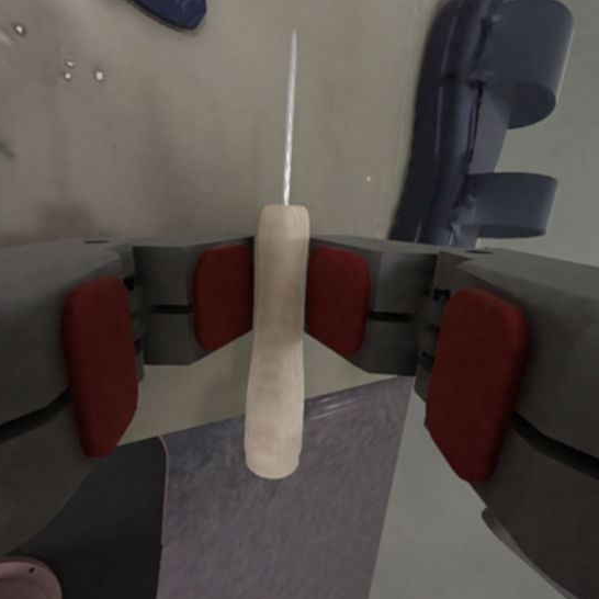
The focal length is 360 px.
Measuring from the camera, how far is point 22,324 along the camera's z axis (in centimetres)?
4.2

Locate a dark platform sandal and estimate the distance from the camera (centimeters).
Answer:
(497, 37), 30.4 centimeters

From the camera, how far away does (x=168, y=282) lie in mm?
94

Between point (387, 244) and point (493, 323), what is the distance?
0.197 feet

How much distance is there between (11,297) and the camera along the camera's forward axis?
0.134 ft

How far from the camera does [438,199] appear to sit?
1.067ft

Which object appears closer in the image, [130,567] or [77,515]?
[77,515]

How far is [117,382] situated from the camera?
2.48 inches

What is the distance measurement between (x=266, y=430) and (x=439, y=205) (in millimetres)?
263

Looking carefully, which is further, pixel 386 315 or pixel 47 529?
pixel 47 529

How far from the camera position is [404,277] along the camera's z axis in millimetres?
97

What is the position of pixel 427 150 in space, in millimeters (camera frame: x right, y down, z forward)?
(105, -123, 336)

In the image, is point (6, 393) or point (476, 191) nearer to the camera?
point (6, 393)

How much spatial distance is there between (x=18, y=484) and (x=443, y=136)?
35.9 centimetres

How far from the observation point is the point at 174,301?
0.096 meters

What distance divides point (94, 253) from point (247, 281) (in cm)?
5.8

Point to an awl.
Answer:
(271,398)

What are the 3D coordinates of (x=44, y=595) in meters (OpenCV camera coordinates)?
(-0.307, 0.357, 0.371)

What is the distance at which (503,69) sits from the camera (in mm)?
302
